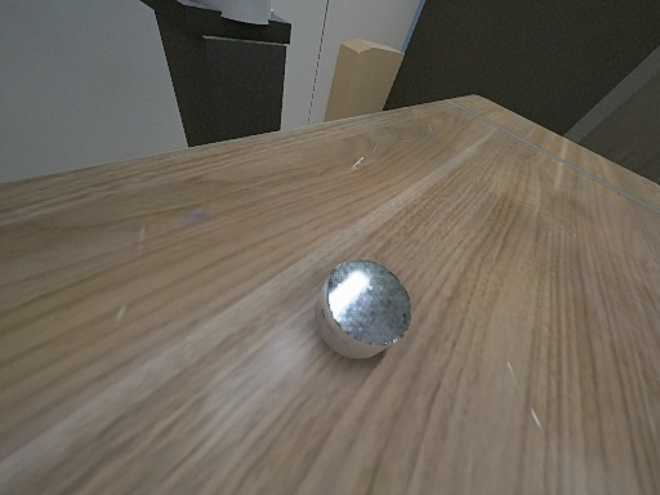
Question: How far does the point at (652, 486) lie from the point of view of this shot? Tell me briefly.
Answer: 3.3 inches or so.

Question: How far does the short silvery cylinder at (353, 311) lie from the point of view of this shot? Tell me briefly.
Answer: 3.0 inches or so.

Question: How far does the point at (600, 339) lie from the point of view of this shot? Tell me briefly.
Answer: 5.0 inches or so.

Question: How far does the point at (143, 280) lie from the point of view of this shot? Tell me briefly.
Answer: 3.3 inches or so.

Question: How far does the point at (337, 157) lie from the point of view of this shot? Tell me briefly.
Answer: 7.0 inches or so.

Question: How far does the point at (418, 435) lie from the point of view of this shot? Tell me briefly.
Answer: 3.0 inches or so.

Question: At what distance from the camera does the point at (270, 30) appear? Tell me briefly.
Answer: It's about 13.6 inches away.

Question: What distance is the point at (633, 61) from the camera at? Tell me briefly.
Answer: It's roughly 38.9 inches from the lens.

